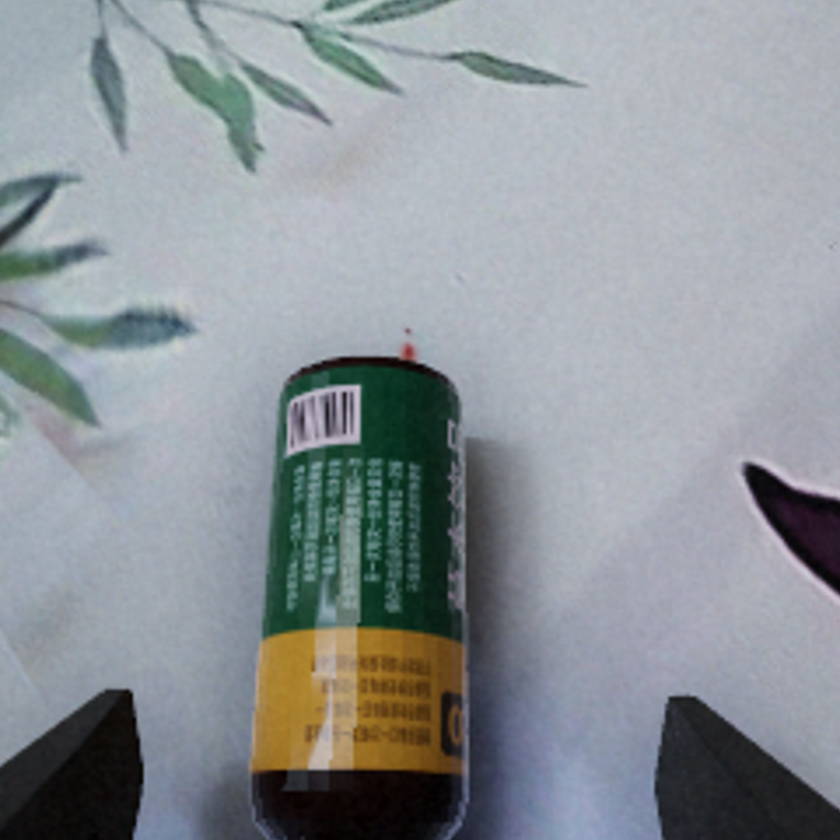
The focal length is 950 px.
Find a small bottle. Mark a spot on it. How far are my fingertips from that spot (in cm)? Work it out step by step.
Where the fingertips would meet: at (399, 735), depth ≈ 10.7 cm
Small bottle: at (355, 439), depth ≈ 11.3 cm
Forward = object depth - fingertip depth = 11.3 - 10.7 = 0.6 cm
Right of the fingertips ≈ -0.5 cm
Down from the fingertips ≈ -3.3 cm
Distance = √(forward² + right² + down²) = √(0.6² + (-0.5)² + (-3.3)²) = 3.4 cm
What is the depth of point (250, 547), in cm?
13.3
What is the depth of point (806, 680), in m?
0.124
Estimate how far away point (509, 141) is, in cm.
16.3
